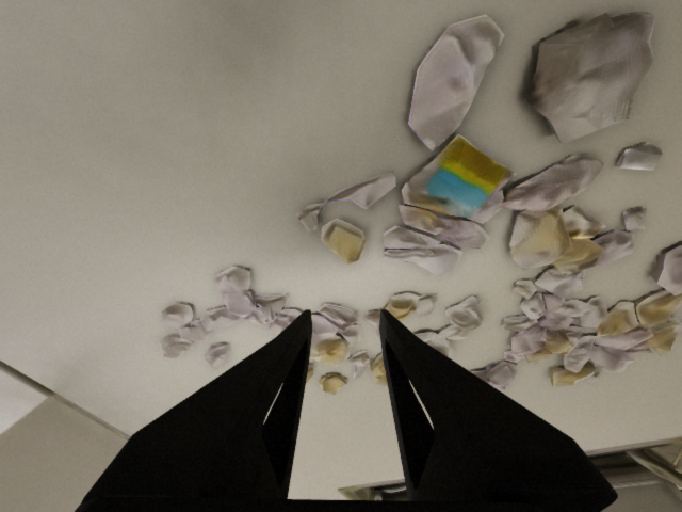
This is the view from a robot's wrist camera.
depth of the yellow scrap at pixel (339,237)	14.0 cm
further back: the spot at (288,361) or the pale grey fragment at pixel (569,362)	the pale grey fragment at pixel (569,362)
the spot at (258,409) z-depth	4.8 cm
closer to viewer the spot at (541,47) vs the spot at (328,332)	the spot at (541,47)
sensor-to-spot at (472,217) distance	13.1 cm
